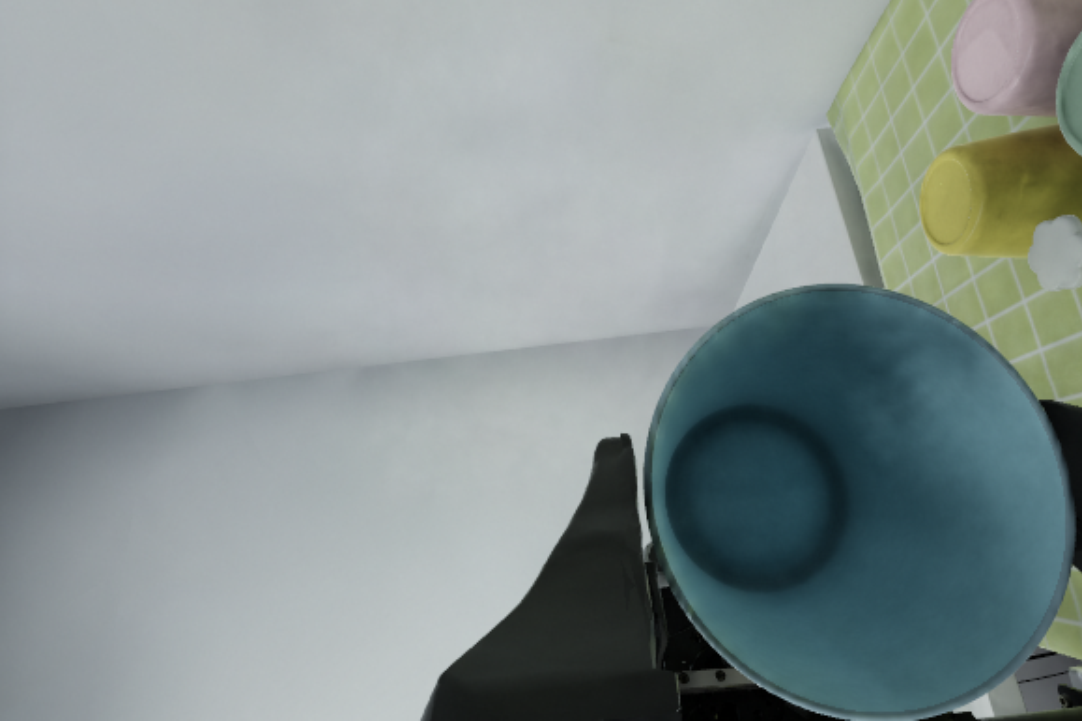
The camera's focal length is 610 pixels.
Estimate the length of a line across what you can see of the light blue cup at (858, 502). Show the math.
Actual size ≈ 7.6 cm
Endpoints: (713, 648), (1005, 356)
Apparent size = √((1005 − 713)² + (648 − 356)²) = 413 px
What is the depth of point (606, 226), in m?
1.03
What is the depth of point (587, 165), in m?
0.84
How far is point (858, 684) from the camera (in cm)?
11.1
